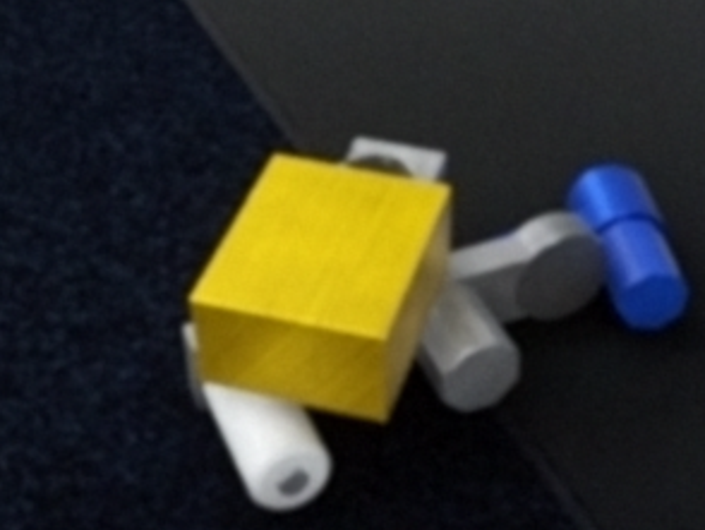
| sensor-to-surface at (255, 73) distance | 420 mm |
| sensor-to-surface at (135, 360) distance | 328 mm |
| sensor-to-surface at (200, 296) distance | 285 mm |
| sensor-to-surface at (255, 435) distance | 290 mm |
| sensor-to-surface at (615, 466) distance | 302 mm |
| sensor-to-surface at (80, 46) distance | 433 mm |
